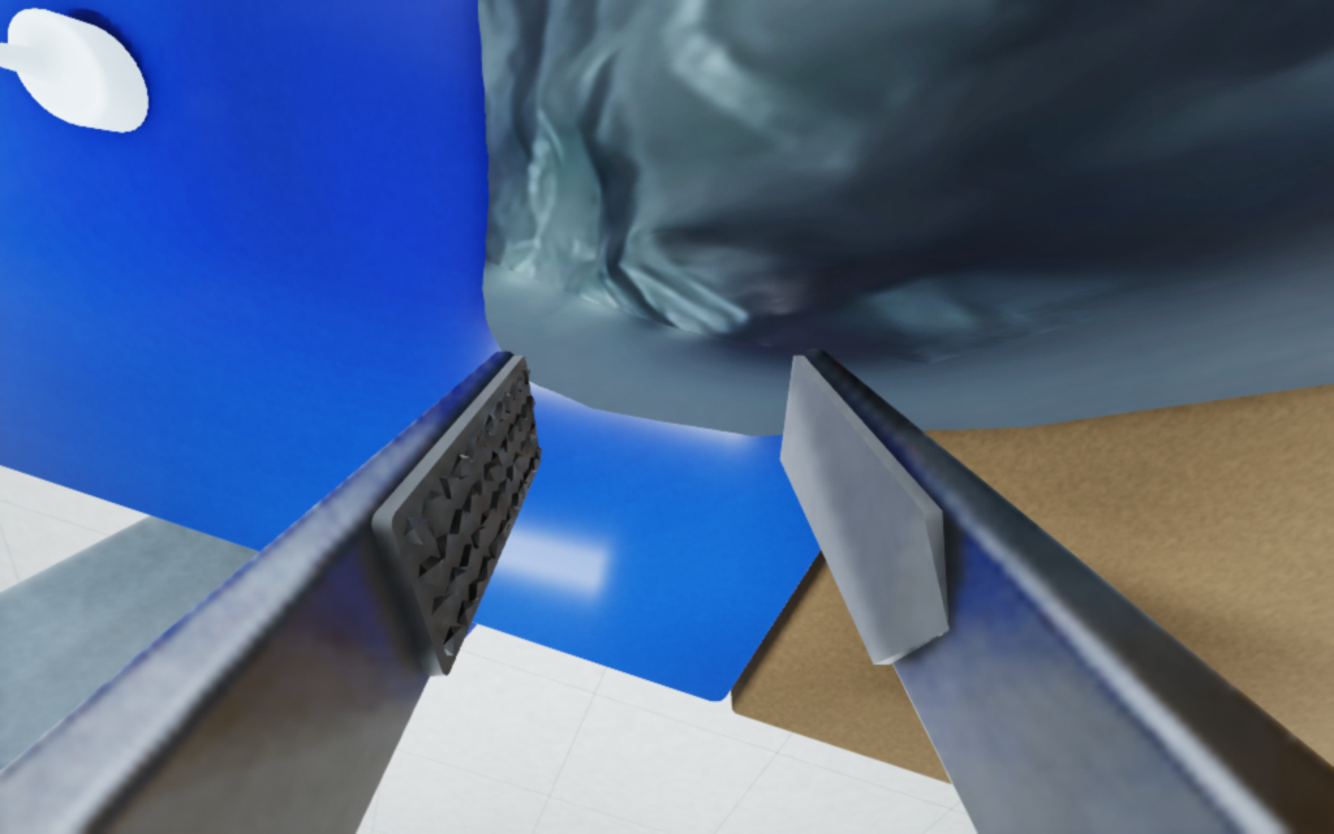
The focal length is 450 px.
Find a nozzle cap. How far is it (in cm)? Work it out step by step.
Location: (56, 64)
Endpoints: (55, 115), (98, 28)
Size in pixels = sqrt((98 - 55)^2 + (115 - 28)^2) = 97 px
Real size: about 3.4 cm
Depth = focal length * real size / size in pixels = 450 * 3.4 / 97 = 15.8 cm
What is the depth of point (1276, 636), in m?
0.214
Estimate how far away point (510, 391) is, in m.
0.079
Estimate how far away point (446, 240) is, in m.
0.177
